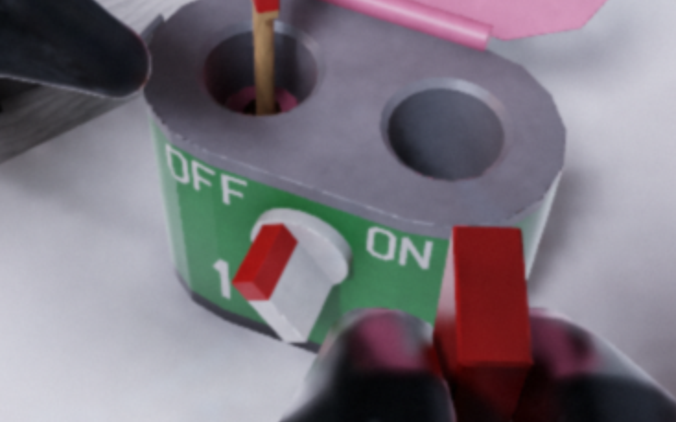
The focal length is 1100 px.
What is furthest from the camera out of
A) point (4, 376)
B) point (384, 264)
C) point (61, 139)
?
point (61, 139)

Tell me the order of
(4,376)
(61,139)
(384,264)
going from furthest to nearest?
(61,139), (4,376), (384,264)

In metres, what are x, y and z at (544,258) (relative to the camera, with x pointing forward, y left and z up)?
(0.347, -0.065, -0.015)

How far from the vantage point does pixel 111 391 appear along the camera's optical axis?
1.040 ft

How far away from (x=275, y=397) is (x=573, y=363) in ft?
0.801

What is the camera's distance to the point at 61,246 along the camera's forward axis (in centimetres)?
34.4

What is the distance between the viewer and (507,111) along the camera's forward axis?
0.897 ft

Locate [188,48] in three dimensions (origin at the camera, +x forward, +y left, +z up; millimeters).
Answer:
(282, 38, 41)

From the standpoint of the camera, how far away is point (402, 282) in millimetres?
276

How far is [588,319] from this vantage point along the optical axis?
335 mm

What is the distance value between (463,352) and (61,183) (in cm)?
29.7

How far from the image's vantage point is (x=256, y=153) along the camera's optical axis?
0.263 m

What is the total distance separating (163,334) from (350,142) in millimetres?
98

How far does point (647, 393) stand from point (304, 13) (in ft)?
0.746

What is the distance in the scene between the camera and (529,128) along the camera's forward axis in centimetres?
27.0

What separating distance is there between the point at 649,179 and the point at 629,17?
77 millimetres

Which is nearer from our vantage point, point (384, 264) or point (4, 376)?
point (384, 264)

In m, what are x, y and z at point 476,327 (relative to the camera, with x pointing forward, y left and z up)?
(0.079, -0.010, -0.008)

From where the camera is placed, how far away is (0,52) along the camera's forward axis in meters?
0.187

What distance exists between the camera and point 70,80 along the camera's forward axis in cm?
18.7

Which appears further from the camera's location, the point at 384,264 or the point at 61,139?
the point at 61,139

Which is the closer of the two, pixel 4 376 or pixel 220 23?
pixel 220 23

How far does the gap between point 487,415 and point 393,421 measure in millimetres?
16
